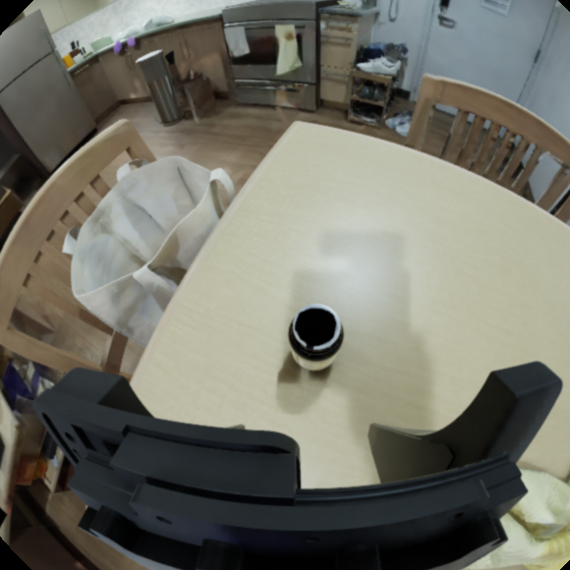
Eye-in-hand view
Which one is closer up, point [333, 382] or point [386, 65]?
Point [333, 382].
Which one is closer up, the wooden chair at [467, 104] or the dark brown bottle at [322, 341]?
The dark brown bottle.
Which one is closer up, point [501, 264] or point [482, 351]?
Point [482, 351].
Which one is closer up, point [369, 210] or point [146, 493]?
Point [146, 493].
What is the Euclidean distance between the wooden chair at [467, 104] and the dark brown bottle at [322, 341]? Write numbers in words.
Sixty-one centimetres.
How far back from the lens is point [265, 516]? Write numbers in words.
Two centimetres.
